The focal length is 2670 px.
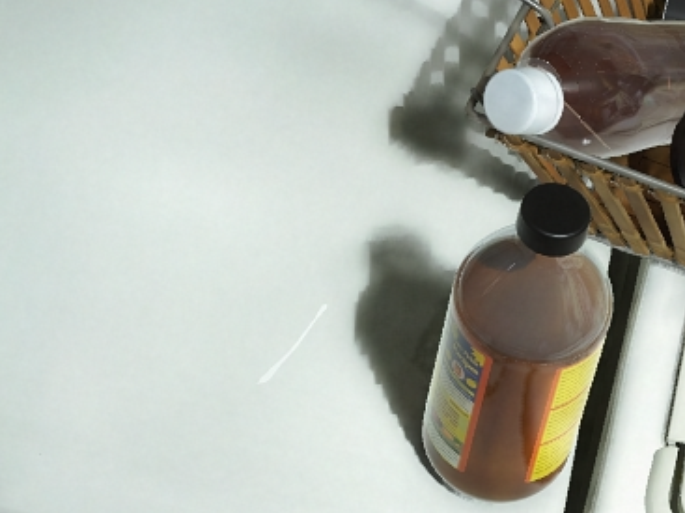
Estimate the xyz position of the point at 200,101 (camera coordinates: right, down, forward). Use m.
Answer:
(-0.072, -0.079, 1.365)

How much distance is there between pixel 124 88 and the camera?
136.5 centimetres

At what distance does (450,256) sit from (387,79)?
4.61 inches

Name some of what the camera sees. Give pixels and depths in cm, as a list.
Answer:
- amber bottle (542, 346): 112.9 cm

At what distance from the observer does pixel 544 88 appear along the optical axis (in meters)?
1.217

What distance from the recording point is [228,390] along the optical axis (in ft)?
4.132

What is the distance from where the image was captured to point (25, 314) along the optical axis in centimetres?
127.4

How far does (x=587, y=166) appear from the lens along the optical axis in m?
1.237

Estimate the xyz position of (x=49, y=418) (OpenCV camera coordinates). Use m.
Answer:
(-0.136, 0.075, 1.237)

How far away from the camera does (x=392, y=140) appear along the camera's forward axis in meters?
1.363

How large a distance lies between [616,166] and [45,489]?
0.985 ft

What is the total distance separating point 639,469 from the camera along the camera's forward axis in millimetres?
1253

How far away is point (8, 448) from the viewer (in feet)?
4.018
